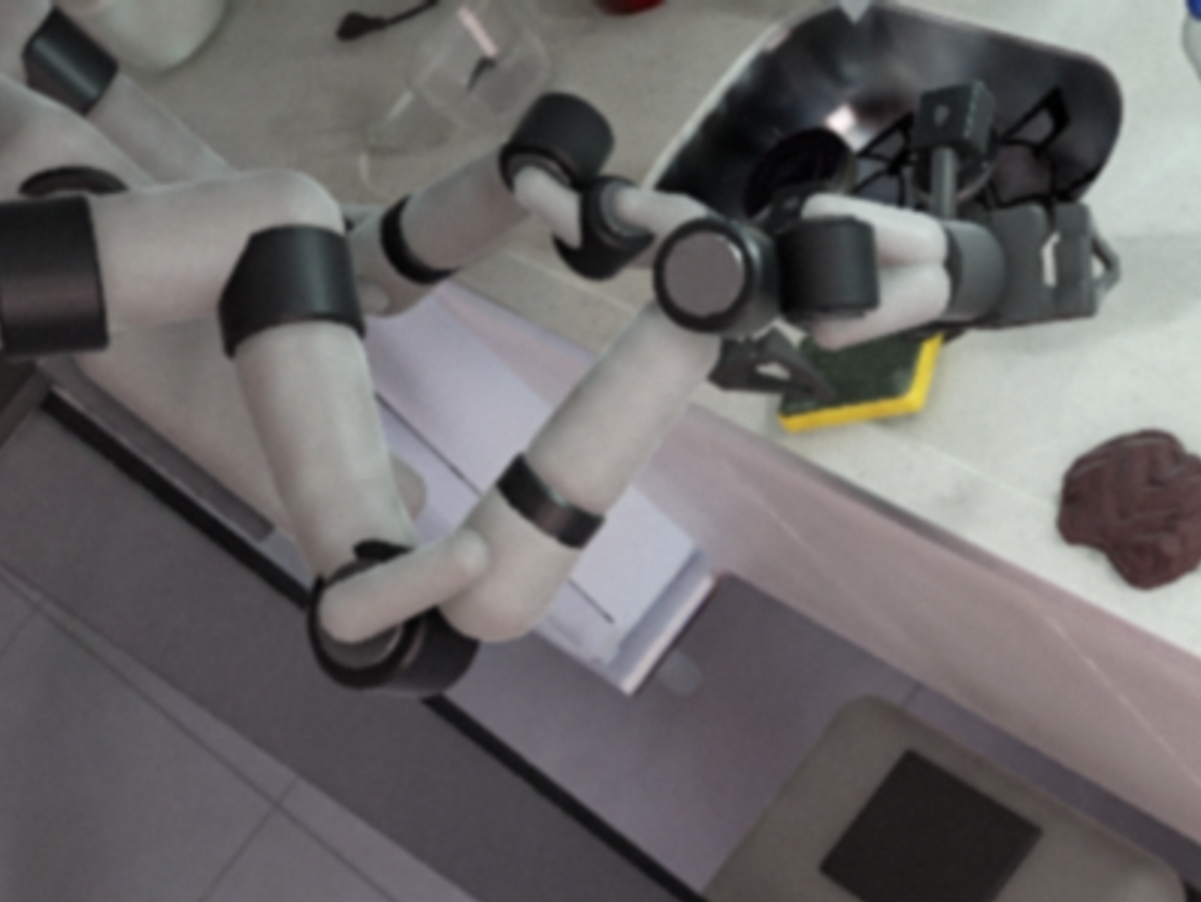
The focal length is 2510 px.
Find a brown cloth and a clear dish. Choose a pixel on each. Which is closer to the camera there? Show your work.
Brown cloth: pixel (1196, 503), depth ≈ 155.1 cm
Clear dish: pixel (437, 68), depth ≈ 233.8 cm
Depths: 155.1 < 233.8
Answer: brown cloth
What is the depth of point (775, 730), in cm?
285.9
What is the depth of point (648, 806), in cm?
290.9
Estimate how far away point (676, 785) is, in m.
2.903
